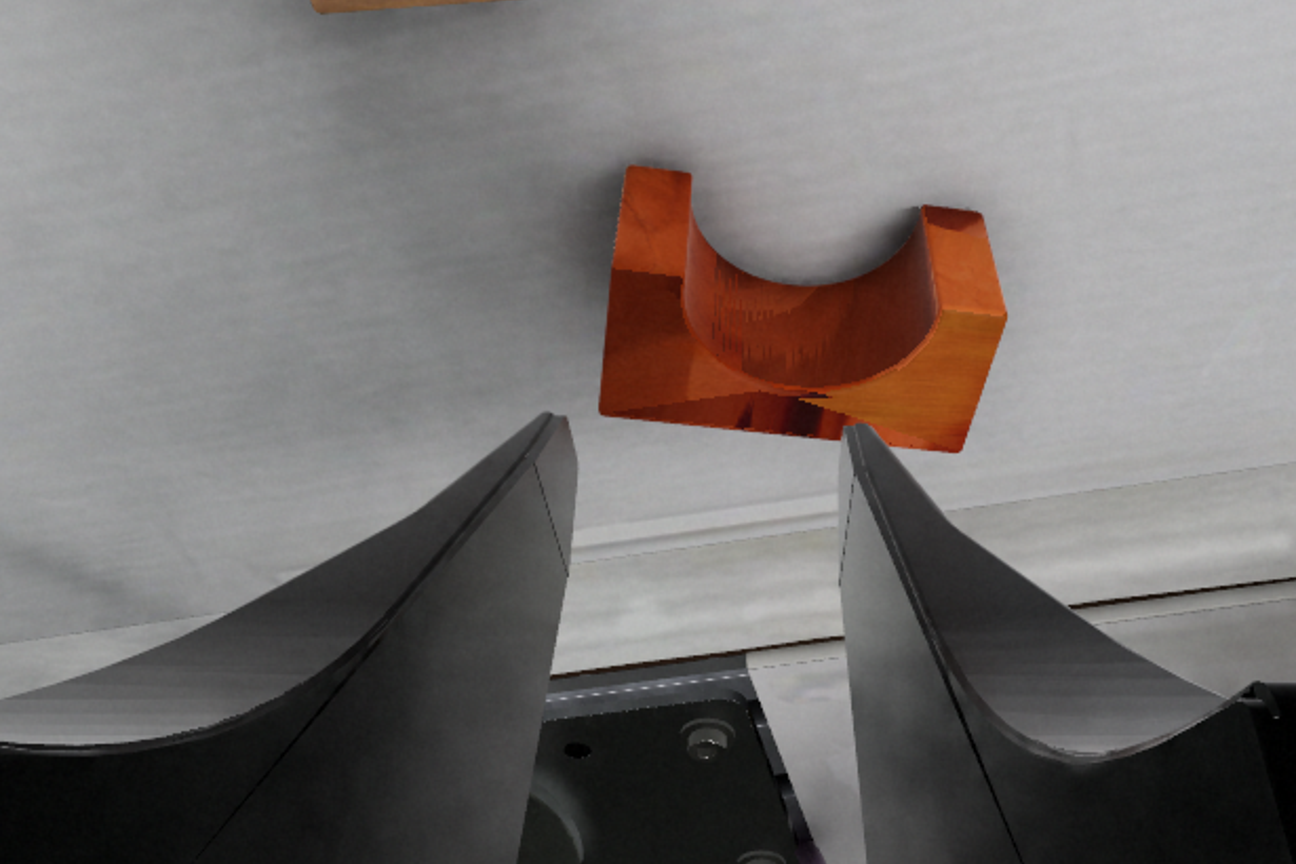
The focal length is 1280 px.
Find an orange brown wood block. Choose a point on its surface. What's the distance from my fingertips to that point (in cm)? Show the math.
Where the fingertips would meet: pixel (698, 412), depth ≈ 14.4 cm
Orange brown wood block: pixel (679, 363), depth ≈ 19.5 cm
Forward = object depth - fingertip depth = 19.5 - 14.4 = 5.1 cm
Right of the fingertips ≈ -0.8 cm
Down from the fingertips ≈ -0.7 cm
Distance = √(forward² + right² + down²) = √(5.1² + (-0.8)² + (-0.7)²) = 5.2 cm
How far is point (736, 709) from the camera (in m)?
0.28
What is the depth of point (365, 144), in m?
0.20
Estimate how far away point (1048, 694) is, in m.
0.07
